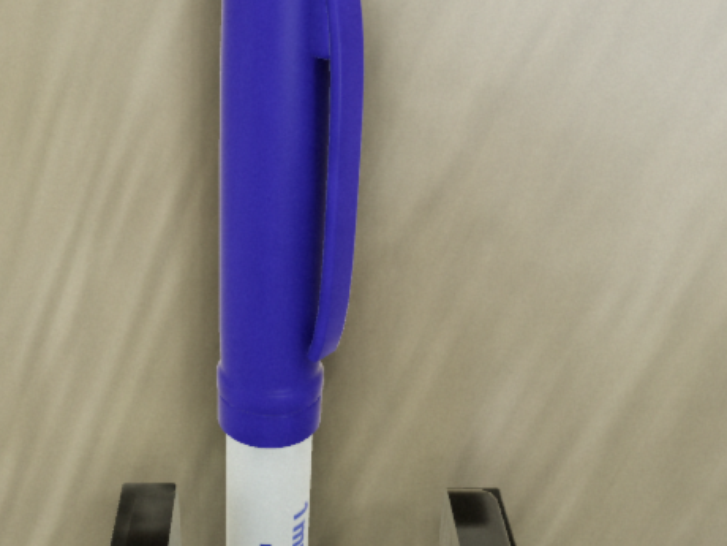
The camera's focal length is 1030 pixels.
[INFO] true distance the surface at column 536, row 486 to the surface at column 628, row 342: 2.5 centimeters
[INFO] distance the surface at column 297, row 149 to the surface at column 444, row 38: 2.3 centimeters
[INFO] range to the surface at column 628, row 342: 13.8 centimeters
